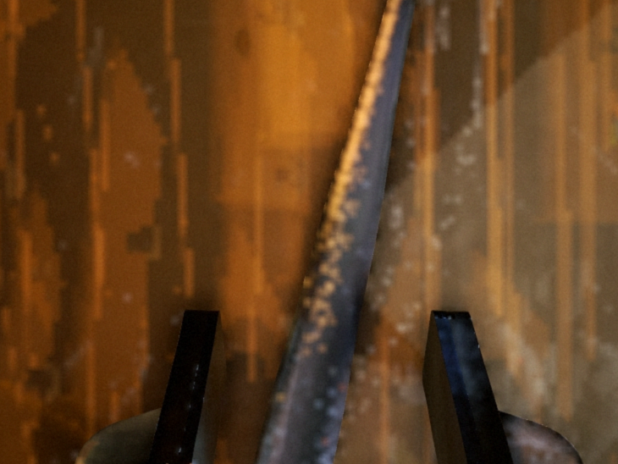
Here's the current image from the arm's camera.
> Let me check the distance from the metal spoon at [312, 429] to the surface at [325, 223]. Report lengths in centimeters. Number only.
4.3
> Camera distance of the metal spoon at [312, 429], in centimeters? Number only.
13.8
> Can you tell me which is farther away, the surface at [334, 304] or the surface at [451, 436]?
surface at [334, 304]
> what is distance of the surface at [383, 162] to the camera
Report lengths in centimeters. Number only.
13.2
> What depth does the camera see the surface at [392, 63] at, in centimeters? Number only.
13.0
